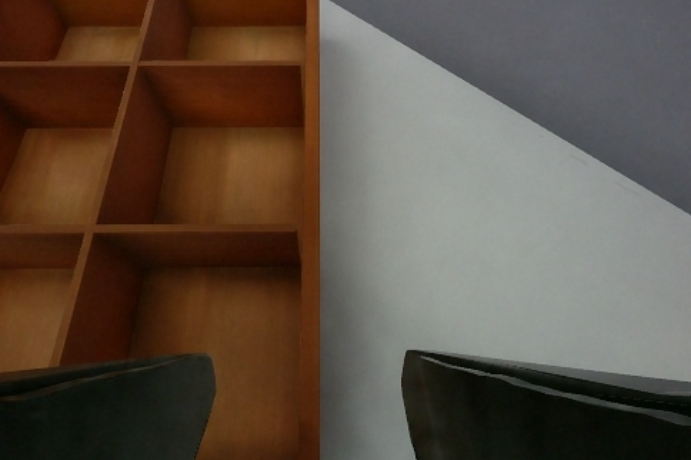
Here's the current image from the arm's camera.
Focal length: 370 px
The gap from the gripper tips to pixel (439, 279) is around 12.1 cm.
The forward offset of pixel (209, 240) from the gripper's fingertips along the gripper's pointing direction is 6.3 cm.
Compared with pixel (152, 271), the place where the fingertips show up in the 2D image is lower.
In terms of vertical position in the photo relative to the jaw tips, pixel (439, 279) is further up.
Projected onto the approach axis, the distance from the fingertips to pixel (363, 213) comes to 12.0 cm.
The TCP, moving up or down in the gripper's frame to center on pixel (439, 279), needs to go 4.7 cm down.
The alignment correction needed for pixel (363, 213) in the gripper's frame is 2.7 cm to the right and 2.3 cm down.
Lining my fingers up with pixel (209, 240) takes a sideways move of 4.1 cm to the left.
